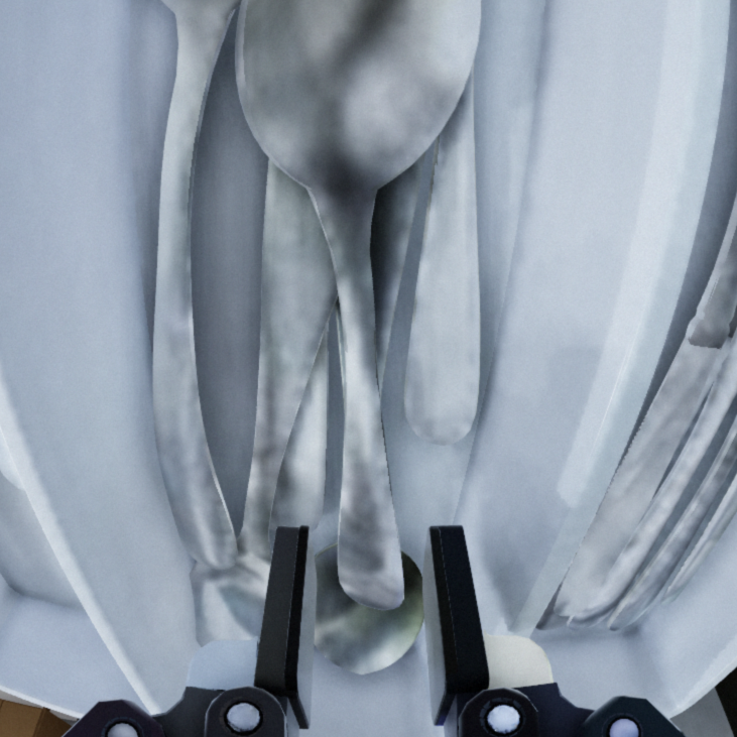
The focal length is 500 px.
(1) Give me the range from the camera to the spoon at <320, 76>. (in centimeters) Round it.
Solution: 6 cm from the camera.
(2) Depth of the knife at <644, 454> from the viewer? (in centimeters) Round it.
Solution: It's roughly 11 cm from the lens.
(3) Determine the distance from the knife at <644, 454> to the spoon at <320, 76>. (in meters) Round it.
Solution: Around 0.11 m, point to point.
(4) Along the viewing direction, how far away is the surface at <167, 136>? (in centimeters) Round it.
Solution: Looks like 7 cm.
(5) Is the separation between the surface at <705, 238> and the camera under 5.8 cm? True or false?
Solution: False.
